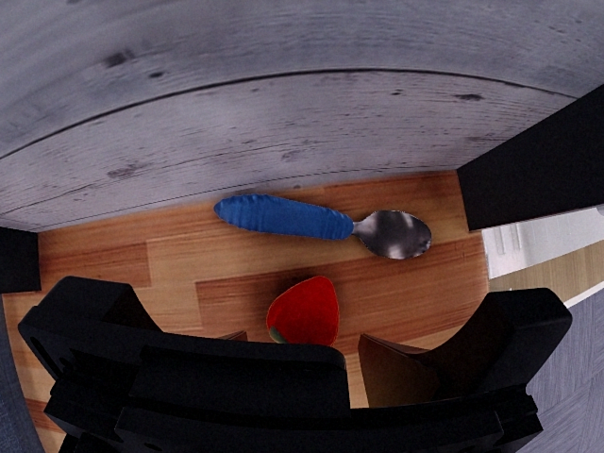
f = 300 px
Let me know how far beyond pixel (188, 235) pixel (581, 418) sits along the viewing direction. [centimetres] 58.6 centimetres
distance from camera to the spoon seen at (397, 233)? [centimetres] 19.0 centimetres
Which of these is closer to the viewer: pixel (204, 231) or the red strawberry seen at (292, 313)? the red strawberry seen at (292, 313)
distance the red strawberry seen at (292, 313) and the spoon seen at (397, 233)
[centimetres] 8.8 centimetres
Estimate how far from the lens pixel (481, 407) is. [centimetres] 3.6 centimetres
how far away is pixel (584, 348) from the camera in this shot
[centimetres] 80.6 centimetres
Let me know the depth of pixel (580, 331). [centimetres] 81.3 centimetres
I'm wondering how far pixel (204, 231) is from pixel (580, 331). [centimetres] 142.4 centimetres
